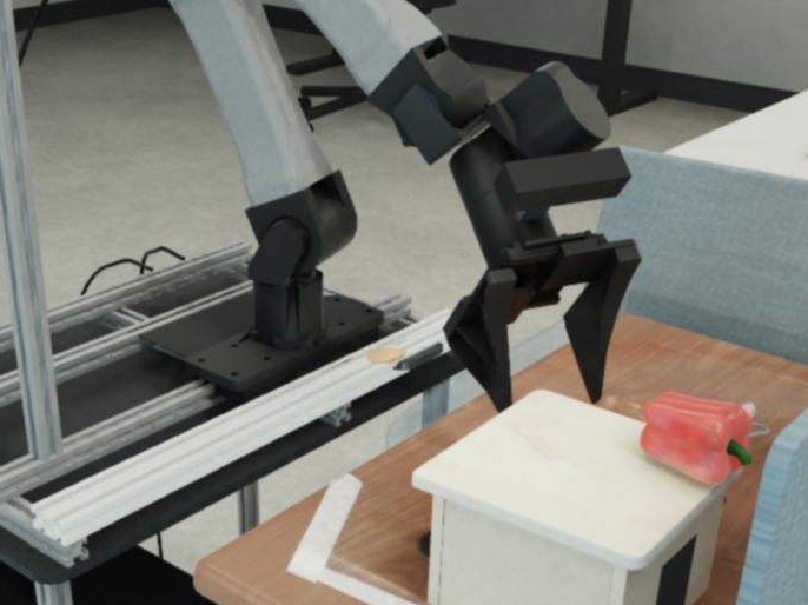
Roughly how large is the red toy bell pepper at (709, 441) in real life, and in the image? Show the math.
Real size ≈ 6.3 cm
Edges: (643, 429), (747, 448)
Apparent size = √((747 - 643)² + (448 - 429)²) = 106 px
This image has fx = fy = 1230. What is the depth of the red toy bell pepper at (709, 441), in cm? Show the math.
Distance from the camera = focal length · real size / apparent size = 1230 · 6.3 / 106 = 73.1 cm
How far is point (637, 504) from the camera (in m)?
0.724
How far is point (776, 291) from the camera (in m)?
1.178
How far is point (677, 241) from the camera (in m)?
1.228
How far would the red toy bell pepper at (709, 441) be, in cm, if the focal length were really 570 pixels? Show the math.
Distance from the camera = focal length · real size / apparent size = 570 · 6.3 / 106 = 33.9 cm
